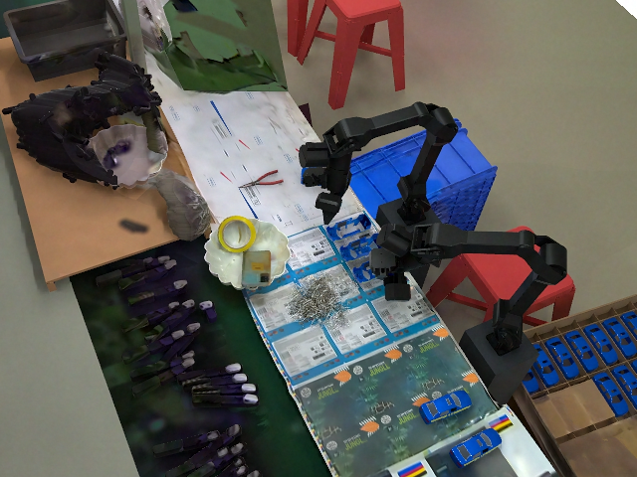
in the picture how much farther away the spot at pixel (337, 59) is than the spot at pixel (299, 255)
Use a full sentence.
The camera's distance to the spot at pixel (337, 59) is greater than its distance to the spot at pixel (299, 255) by 4.2 feet.
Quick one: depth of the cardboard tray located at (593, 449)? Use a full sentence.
Looking through the camera, the cardboard tray located at (593, 449) is about 6.3 feet away.
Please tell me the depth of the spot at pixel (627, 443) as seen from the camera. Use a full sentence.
The distance from the camera to the spot at pixel (627, 443) is 6.4 feet.
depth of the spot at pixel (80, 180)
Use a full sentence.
The spot at pixel (80, 180) appears at a camera distance of 6.6 feet.
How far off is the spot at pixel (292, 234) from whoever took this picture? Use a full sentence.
From the viewpoint of this photo, the spot at pixel (292, 234) is 6.6 feet away.
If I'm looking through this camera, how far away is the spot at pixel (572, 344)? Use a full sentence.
The spot at pixel (572, 344) is at a depth of 7.1 feet.
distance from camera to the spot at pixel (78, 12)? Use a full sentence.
The range from the camera to the spot at pixel (78, 12) is 7.8 feet.
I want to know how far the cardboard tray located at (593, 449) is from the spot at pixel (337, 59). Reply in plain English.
Straight-line distance, the cardboard tray located at (593, 449) to the spot at pixel (337, 59): 6.6 feet.
